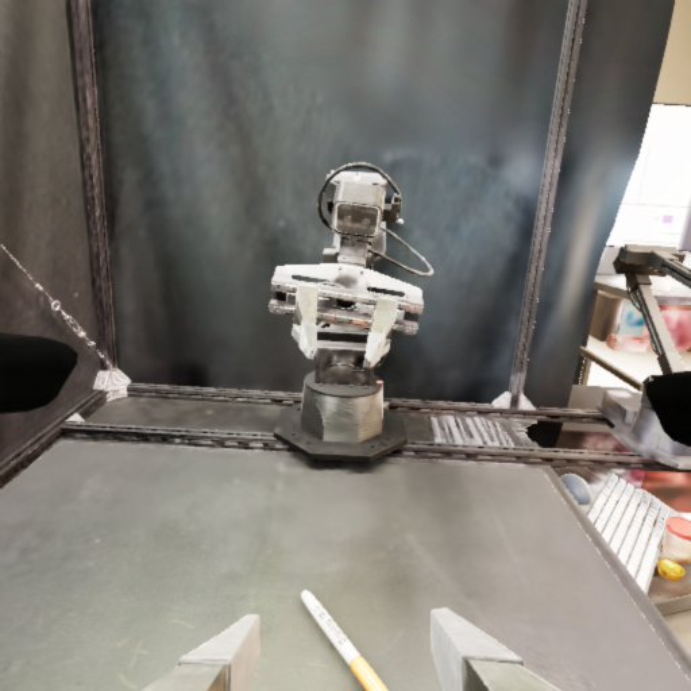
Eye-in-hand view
the orange pen cap lateral position vs fingertips (millimetres) = right: 18
the spot at pixel (97, 679) lateral position vs fingertips (millimetres) = left: 195
the spot at pixel (130, 651) lateral position vs fingertips (millimetres) = left: 181
the spot at pixel (382, 670) lateral position vs fingertips (millimetres) = right: 30
fingertip distance (the marker pen @ (346, 651)) (millimetres) = 328
